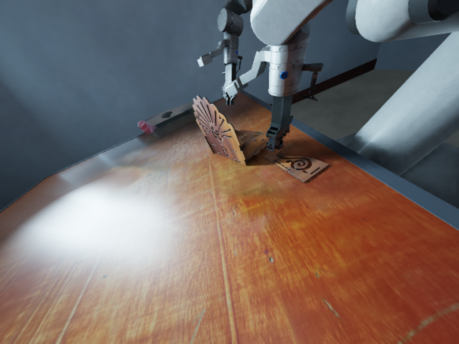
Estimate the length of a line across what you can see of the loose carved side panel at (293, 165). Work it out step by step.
Actual span ~ 16.1 cm
Endpoints: (264, 155), (317, 173)
Span in pixels = sqrt((317 - 264)**2 + (173 - 155)**2) = 56 px
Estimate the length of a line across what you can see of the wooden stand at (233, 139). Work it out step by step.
Actual span ~ 24.8 cm
Endpoints: (195, 116), (258, 154)
Span in pixels = sqrt((258 - 195)**2 + (154 - 116)**2) = 74 px
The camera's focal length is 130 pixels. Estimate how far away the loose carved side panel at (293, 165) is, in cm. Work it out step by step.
Distance from the camera = focal length * actual span / span in pixels = 130 * 16.1 / 56 = 37.4 cm
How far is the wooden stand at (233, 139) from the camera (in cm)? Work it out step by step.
Distance from the camera = focal length * actual span / span in pixels = 130 * 24.8 / 74 = 43.6 cm
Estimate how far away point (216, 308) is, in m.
0.219
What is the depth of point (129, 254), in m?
0.352
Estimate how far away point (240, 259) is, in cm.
25.8
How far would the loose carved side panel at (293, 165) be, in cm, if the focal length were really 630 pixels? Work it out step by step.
Distance from the camera = focal length * actual span / span in pixels = 630 * 16.1 / 56 = 181.1 cm
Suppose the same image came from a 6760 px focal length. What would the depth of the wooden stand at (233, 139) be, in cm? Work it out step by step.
Distance from the camera = focal length * actual span / span in pixels = 6760 * 24.8 / 74 = 2265.5 cm
